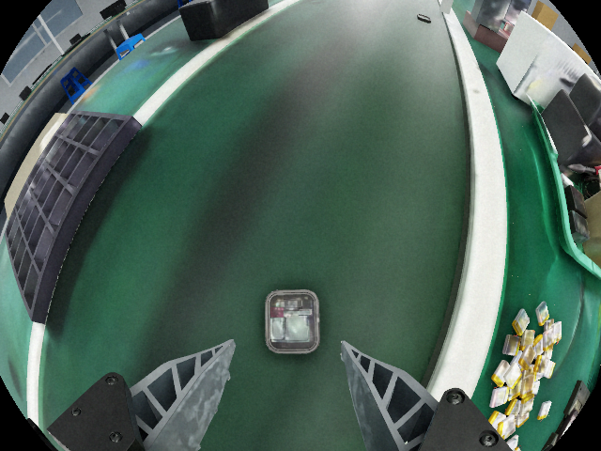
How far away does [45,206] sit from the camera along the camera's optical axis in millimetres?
183

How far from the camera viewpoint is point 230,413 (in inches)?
4.91

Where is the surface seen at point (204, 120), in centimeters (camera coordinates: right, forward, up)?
(-10.8, 22.6, 11.7)

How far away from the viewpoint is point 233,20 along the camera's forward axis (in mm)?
308

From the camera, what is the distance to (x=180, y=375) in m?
0.067

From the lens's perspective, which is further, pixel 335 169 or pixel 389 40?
pixel 389 40

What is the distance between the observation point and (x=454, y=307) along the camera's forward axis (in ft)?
0.443

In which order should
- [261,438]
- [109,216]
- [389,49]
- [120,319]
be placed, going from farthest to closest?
[389,49] → [109,216] → [120,319] → [261,438]

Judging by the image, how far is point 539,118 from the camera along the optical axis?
178 millimetres

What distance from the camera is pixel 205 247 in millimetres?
172

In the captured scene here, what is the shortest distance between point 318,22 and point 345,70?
0.207 metres

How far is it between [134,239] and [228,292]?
0.111 m

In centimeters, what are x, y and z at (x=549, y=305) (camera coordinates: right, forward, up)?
(24.3, 12.0, -7.8)

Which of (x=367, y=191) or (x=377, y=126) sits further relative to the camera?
(x=377, y=126)

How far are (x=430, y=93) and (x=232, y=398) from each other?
0.379 meters

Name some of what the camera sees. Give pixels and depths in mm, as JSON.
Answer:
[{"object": "green tray", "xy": [562, 206], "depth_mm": 131}, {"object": "dark tray", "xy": [41, 241], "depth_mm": 163}, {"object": "case", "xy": [299, 335], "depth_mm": 139}]

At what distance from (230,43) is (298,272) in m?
0.395

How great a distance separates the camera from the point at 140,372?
0.442 ft
